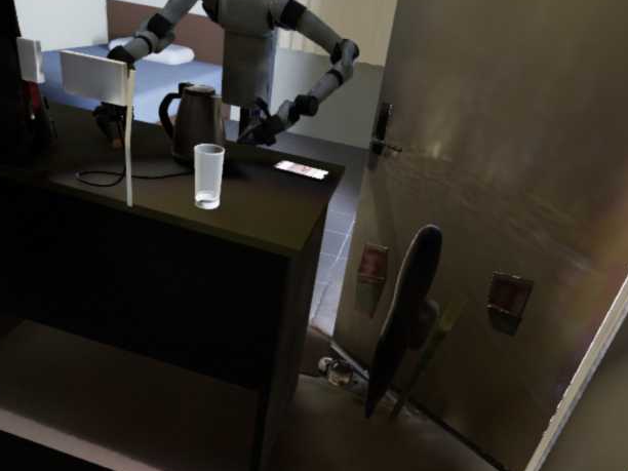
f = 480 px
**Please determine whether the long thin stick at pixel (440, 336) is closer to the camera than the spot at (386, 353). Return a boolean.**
True

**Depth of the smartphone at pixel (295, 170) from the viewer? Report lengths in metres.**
Its depth is about 1.42 meters.

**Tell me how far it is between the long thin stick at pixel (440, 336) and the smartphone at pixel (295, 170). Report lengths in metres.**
They're about 0.62 meters apart.

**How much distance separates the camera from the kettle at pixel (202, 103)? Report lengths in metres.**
The kettle at pixel (202, 103) sits about 1.28 meters away.

